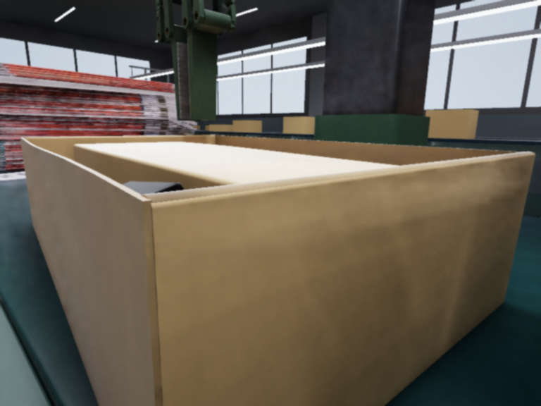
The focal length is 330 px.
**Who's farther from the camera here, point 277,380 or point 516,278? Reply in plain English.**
Point 516,278, I'd say.

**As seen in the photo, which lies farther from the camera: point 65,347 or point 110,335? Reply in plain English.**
Farther: point 65,347

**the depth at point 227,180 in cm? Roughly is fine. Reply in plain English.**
The camera is 9 cm from point 227,180.

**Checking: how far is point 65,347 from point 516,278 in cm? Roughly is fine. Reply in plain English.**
I get 21 cm.

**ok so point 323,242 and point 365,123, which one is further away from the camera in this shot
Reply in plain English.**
Point 365,123.

